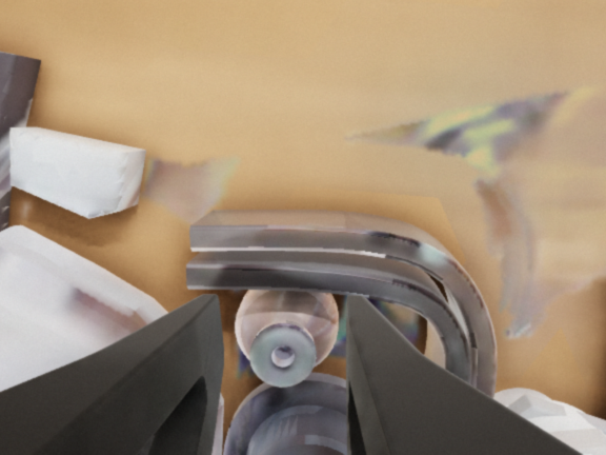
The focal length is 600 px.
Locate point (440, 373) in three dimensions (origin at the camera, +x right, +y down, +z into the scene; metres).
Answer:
(0.014, 0.015, 0.062)

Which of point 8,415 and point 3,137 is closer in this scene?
point 8,415

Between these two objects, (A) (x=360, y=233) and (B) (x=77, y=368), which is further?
(A) (x=360, y=233)

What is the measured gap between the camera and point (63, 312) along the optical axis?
0.346ft

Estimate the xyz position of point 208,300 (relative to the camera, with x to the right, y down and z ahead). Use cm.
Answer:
(-1.5, 1.2, 9.7)

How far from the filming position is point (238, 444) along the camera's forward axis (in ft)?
0.428

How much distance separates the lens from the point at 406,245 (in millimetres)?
107

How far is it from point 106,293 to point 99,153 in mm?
27

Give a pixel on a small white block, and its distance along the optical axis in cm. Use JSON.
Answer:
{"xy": [69, 174], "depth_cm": 11.8}

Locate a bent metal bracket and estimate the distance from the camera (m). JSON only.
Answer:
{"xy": [277, 232], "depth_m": 0.108}

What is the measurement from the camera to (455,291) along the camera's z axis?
0.107 meters

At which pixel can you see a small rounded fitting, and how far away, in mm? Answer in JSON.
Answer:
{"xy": [269, 341], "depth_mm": 110}

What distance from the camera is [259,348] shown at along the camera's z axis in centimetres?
11.0

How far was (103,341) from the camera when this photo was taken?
10.6cm

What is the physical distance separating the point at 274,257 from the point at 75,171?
0.136 feet

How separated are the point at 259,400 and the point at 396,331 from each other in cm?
6.0

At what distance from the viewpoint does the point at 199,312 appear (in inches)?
3.52

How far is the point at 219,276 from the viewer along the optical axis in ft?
0.360

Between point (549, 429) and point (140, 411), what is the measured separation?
3.00 inches
